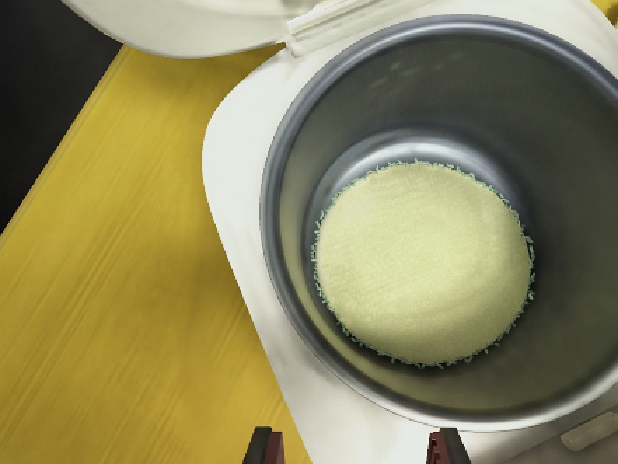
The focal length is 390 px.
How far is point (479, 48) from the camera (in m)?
0.213
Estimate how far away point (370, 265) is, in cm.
28.8
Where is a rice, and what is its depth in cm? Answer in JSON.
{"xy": [395, 292], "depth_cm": 28.5}
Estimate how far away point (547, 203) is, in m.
0.287
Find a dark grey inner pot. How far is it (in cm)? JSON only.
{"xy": [561, 181], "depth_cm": 26.3}
